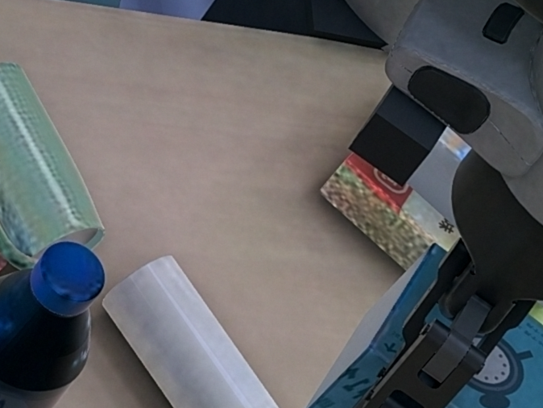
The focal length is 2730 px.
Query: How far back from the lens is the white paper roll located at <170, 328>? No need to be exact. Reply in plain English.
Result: Roughly 1.4m.
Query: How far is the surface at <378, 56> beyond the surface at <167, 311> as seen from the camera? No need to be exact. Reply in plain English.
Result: My estimate is 0.2m.
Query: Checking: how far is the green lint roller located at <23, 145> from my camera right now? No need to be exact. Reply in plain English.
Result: Approximately 1.4m.
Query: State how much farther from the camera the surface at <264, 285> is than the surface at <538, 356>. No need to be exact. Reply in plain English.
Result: 0.3m.
